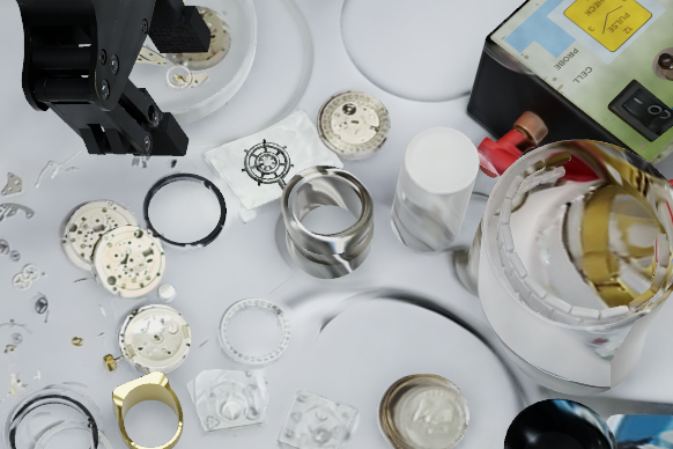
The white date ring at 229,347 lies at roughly 71.9 cm from the camera.
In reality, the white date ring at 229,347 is 2.6 cm wide.
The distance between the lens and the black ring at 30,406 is 70.7 cm.
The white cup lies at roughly 66.4 cm from the camera.
